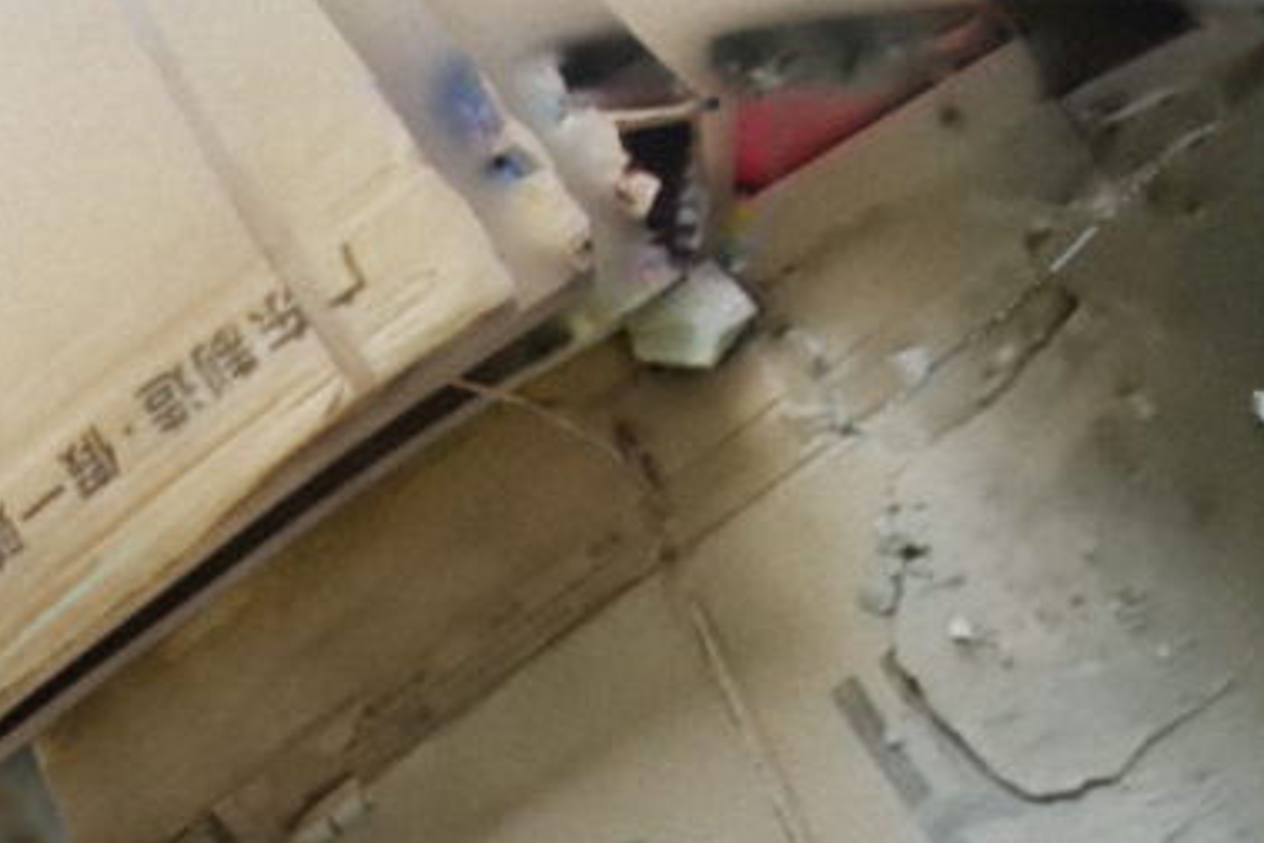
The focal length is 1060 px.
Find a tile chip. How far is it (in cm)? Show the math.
Pixel: (653, 332)
Endpoints: (643, 364), (738, 288)
Size in the image = √((738 - 643)² + (364 - 288)²) = 122 px
Real size ≈ 5.3 cm
Distance from the camera = focal length × real size / size in the image = 1060 × 5.3 / 122 = 46.0 cm
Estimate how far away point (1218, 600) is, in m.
0.441
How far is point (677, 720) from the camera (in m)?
0.441
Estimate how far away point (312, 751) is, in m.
0.443
